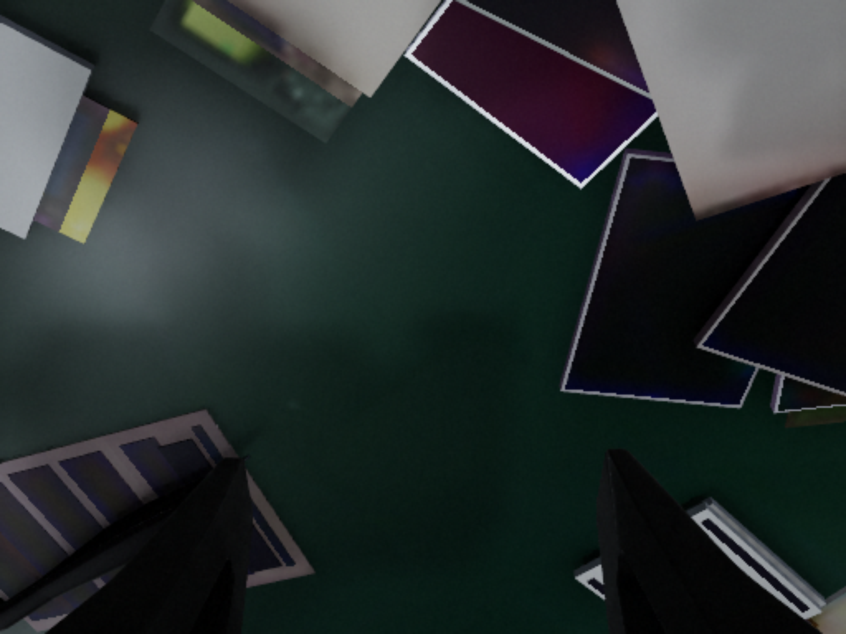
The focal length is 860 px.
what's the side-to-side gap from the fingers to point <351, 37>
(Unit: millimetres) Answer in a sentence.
I need to move sideways to line up with point <351, 37>, and the move is 13 millimetres to the left.
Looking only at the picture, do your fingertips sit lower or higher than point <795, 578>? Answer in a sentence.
The fingertips are higher in the picture.
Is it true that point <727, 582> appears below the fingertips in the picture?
Yes.
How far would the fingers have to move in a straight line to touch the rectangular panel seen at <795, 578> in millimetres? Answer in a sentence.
The straight-line distance between the gripper tips and the rectangular panel seen at <795, 578> is 171 millimetres.
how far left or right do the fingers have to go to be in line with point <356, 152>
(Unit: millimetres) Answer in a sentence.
The TCP must translate sideways to align with point <356, 152>, by 14 millimetres to the left.
